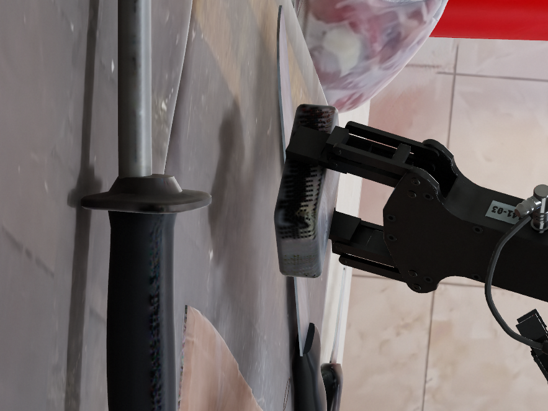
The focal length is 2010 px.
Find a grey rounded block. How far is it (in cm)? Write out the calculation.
Pixel: (304, 246)
Edge pixels: (291, 276), (312, 165)
Apparent size = sqrt((312 - 291)^2 + (276 - 165)^2) = 113 px
Physical size: about 5.7 cm
Depth = focal length * physical size / apparent size = 2010 * 5.7 / 113 = 101.4 cm
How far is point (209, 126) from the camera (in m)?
0.96
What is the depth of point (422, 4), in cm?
144.1
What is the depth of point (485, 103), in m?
2.94
